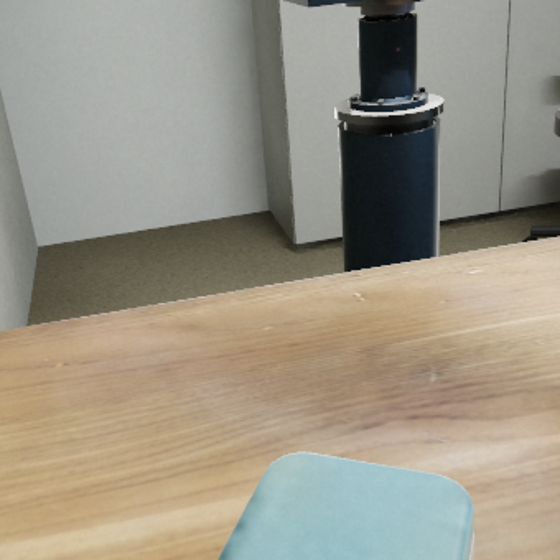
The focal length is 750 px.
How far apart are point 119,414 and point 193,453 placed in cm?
5.8

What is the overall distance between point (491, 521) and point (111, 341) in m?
0.261

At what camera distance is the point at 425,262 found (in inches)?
21.89

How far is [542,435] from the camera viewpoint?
1.204ft

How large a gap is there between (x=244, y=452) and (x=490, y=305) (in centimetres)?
20.4

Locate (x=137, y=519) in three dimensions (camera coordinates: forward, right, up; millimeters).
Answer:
(329, -63, -106)

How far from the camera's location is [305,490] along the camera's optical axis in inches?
10.65

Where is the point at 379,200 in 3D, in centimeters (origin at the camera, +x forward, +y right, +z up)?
(115.4, 14.9, 12.1)

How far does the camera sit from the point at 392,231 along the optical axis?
117.1 cm

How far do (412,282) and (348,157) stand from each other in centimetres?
66.0

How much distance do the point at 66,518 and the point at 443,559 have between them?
17.5 centimetres

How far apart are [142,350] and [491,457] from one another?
0.218 m

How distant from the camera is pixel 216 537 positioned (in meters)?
0.317

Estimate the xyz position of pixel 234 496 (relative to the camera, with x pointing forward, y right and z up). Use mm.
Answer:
(340, -21, -98)

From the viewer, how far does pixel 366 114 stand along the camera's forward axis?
3.644 feet

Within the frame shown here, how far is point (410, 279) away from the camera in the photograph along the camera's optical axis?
533 mm

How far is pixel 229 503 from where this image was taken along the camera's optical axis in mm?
336

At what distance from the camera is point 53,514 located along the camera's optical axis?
33.5 cm
